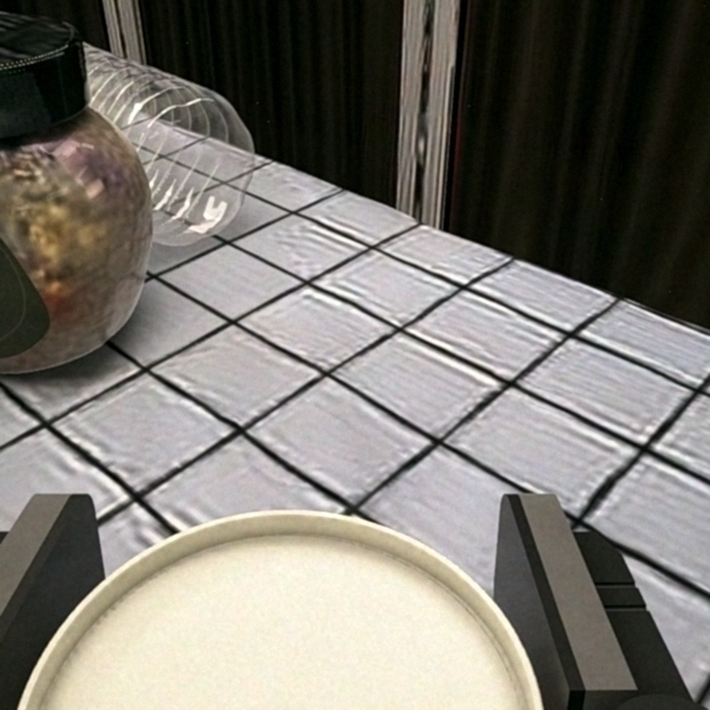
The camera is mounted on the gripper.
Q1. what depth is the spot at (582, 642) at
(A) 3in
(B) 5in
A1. A

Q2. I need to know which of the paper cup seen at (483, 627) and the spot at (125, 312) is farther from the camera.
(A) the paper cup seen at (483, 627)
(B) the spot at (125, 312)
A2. B

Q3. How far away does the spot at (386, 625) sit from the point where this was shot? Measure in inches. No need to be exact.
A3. 4in

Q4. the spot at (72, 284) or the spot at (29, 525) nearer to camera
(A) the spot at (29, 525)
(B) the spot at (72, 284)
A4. A

